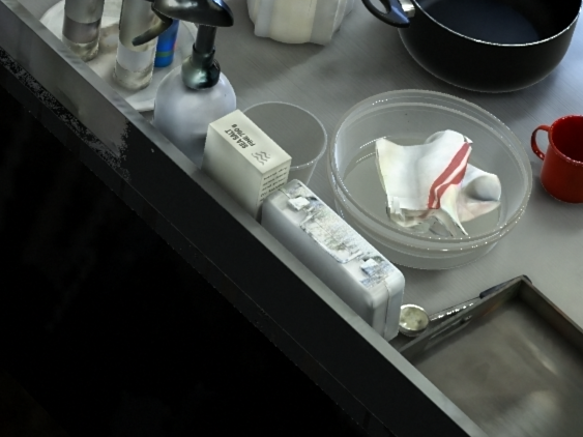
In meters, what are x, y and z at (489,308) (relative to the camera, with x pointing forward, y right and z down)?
(3.520, 0.244, 0.110)

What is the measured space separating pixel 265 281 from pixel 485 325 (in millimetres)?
282

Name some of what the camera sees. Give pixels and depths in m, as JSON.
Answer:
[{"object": "black pot", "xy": [513, 28], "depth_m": 3.901}, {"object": "sea salt box", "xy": [234, 154], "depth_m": 3.430}]

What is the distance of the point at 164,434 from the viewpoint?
4.111 m

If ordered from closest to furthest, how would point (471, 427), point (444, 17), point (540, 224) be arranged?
point (471, 427)
point (540, 224)
point (444, 17)

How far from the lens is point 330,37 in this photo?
12.537 feet

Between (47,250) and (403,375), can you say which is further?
(47,250)

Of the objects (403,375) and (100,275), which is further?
(100,275)

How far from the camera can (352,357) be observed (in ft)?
11.080

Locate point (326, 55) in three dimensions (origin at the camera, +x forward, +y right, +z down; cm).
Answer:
(381.4, 4.7, -21.8)

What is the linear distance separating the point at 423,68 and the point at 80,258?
600mm

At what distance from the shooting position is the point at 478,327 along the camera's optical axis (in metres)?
3.509

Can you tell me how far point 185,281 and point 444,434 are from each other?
689 mm

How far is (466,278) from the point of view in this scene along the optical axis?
3.571 metres

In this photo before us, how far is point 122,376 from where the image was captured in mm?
4131

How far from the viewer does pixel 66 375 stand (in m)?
4.259

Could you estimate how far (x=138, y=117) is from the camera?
139.27 inches

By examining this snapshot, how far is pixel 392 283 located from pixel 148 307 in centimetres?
69.8
